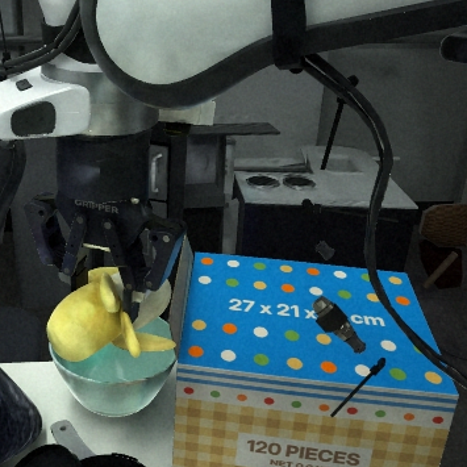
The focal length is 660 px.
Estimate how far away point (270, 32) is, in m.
0.319
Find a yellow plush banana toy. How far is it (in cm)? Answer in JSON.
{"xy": [105, 321], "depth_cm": 55.9}
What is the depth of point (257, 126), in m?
2.459
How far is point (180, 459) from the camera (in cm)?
73.4
